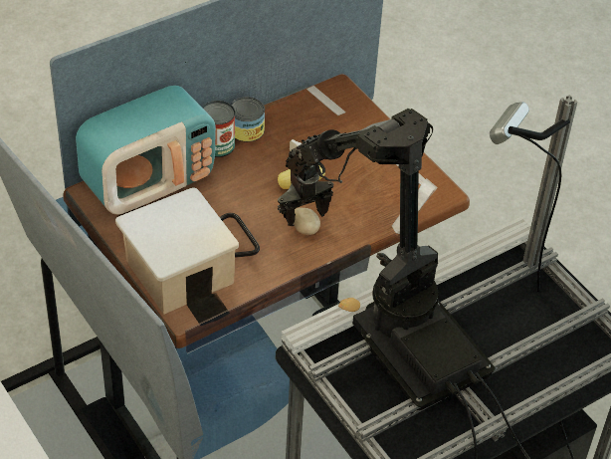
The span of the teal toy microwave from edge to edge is 0.6 ft.
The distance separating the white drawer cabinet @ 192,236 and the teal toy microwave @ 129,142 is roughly 0.7 ft.
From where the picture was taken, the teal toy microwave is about 7.6 ft away.
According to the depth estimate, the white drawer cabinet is 7.4 ft from the camera.
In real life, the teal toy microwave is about 0.8 ft long.
